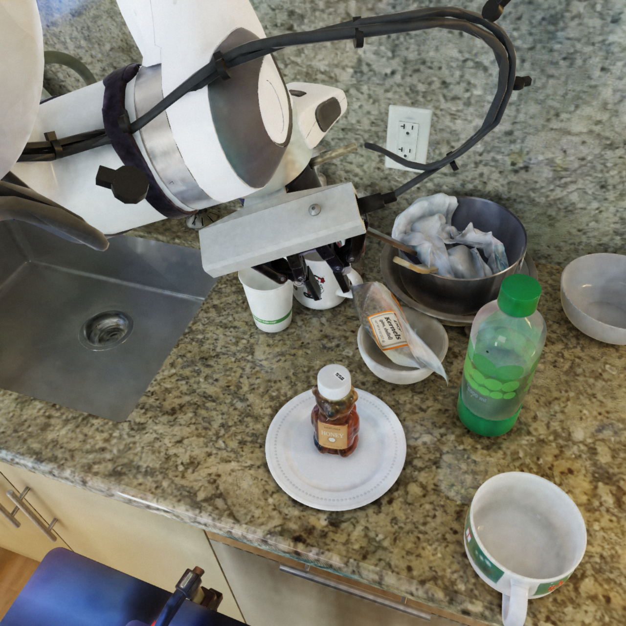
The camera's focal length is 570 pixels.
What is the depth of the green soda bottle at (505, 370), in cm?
66.8
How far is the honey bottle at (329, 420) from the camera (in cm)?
74.8
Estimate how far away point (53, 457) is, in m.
0.782
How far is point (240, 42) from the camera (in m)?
0.349
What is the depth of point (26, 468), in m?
0.788
